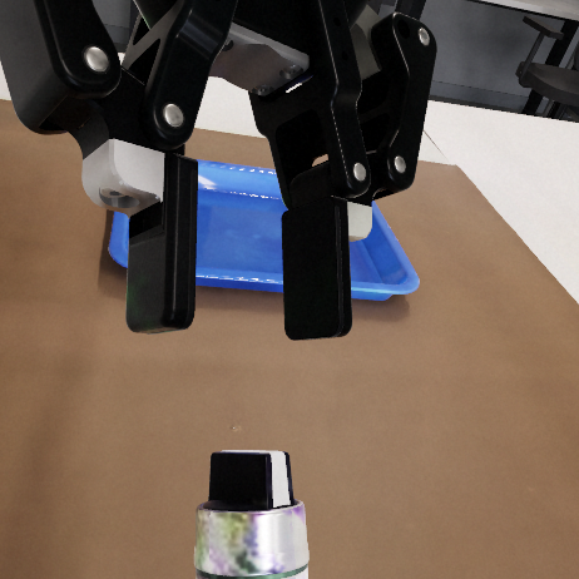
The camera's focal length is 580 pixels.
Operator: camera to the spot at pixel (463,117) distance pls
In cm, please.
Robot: about 130.9 centimetres
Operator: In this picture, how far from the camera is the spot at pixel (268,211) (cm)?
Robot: about 76.8 centimetres
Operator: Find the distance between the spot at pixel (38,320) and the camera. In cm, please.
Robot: about 51.0 centimetres
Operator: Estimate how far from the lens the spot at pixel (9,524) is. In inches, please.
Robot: about 14.7 inches
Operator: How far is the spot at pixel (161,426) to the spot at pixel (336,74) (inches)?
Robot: about 14.3 inches
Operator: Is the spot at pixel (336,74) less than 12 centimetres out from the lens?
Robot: no
